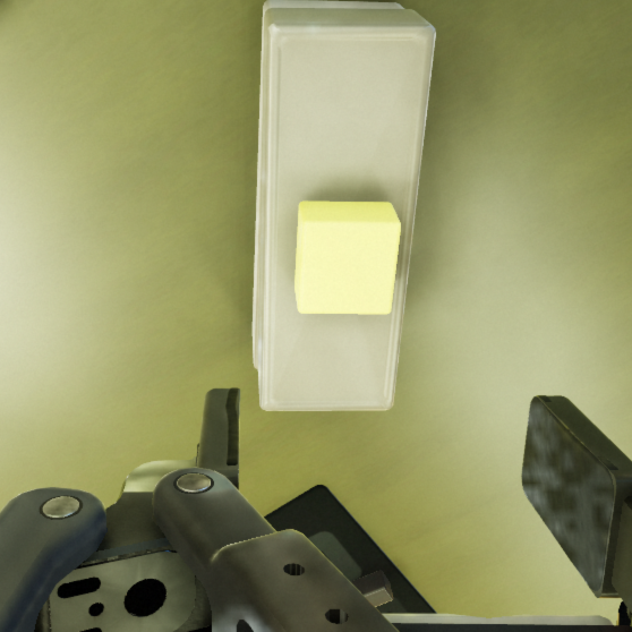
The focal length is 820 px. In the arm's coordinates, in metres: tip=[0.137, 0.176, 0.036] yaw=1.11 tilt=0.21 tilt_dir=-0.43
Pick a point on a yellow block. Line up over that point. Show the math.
Yellow block: pixel (335, 256)
Spot straight below the gripper: (338, 268)
Offset right in the picture ≈ -0.001 m
Offset up in the picture ≈ 0.004 m
Picture right, in the arm's axes = (cos(yaw), sin(yaw)) = (cos(1.11), sin(1.11)) = (0.445, 0.896)
Picture up, in the arm's axes = (-sin(yaw), cos(yaw)) = (-0.896, 0.445)
Move = offset right * picture right + offset up * picture up = -0.001 * (0.445, 0.896) + 0.004 * (-0.896, 0.445) = (-0.004, 0.001) m
New position = tip + move = (0.137, 0.176) + (-0.004, 0.001) = (0.133, 0.177) m
Distance to move = sqrt((-0.004)^2 + 0.001^2) = 0.004 m
Already lined up (within 0.02 m)? 0.004 < 0.02, so yes
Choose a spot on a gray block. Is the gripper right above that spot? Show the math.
Gray block: pixel (332, 125)
Spot straight below the gripper: (338, 268)
Offset right in the picture ≈ -0.002 m
Offset up in the picture ≈ 0.037 m
Picture right, in the arm's axes = (cos(yaw), sin(yaw)) = (cos(1.11), sin(1.11)) = (0.445, 0.896)
Picture up, in the arm's axes = (-sin(yaw), cos(yaw)) = (-0.896, 0.445)
Move = offset right * picture right + offset up * picture up = -0.002 * (0.445, 0.896) + 0.037 * (-0.896, 0.445) = (-0.034, 0.015) m
New position = tip + move = (0.137, 0.176) + (-0.034, 0.015) = (0.103, 0.191) m
Distance to move = sqrt((-0.034)^2 + 0.015^2) = 0.037 m
Lined up (within 0.02 m)? 0.037 >= 0.02, so no
